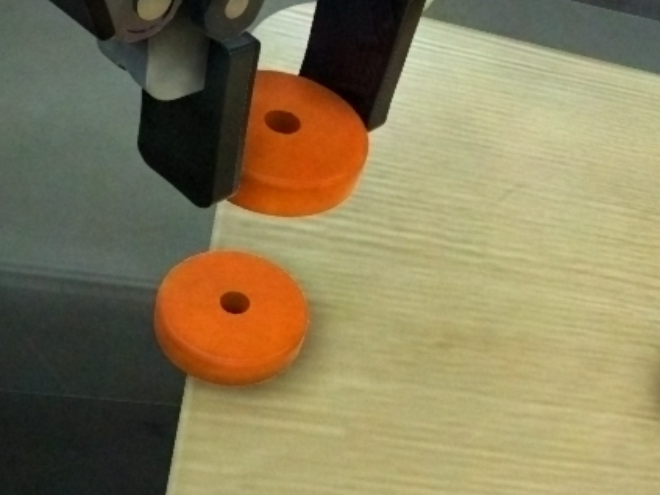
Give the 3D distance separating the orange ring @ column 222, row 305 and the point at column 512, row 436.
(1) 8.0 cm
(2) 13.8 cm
1
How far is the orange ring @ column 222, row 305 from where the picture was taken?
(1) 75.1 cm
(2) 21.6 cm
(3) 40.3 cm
2
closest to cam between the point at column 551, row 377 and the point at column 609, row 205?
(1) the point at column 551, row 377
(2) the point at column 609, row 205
1
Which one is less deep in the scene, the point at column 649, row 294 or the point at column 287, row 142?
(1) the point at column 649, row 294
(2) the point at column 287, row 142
2
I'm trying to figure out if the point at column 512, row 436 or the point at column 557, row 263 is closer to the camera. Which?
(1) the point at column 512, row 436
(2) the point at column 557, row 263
1
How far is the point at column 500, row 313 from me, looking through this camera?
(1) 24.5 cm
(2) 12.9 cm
1
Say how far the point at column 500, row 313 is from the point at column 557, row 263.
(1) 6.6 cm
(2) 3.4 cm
2
